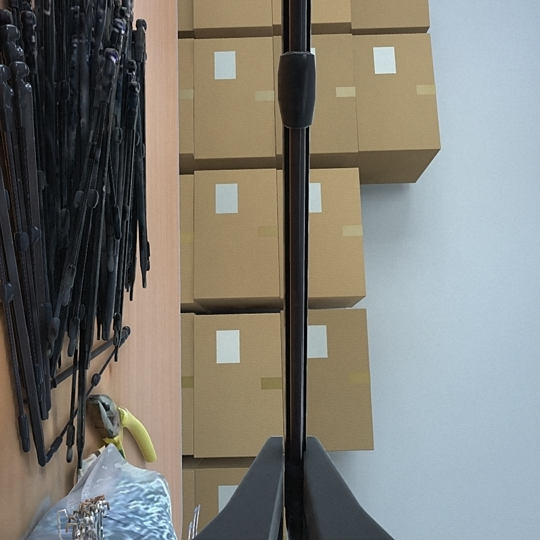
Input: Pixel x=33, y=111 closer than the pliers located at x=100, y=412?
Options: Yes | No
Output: Yes
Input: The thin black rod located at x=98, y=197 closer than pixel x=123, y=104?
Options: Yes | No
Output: Yes
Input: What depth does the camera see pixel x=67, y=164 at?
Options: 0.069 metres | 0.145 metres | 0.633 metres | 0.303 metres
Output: 0.303 metres
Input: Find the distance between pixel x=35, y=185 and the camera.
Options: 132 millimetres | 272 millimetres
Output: 272 millimetres
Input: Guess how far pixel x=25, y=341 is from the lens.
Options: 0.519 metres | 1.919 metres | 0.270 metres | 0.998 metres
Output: 0.270 metres
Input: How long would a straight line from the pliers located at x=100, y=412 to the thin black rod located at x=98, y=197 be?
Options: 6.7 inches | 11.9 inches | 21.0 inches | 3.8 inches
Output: 6.7 inches
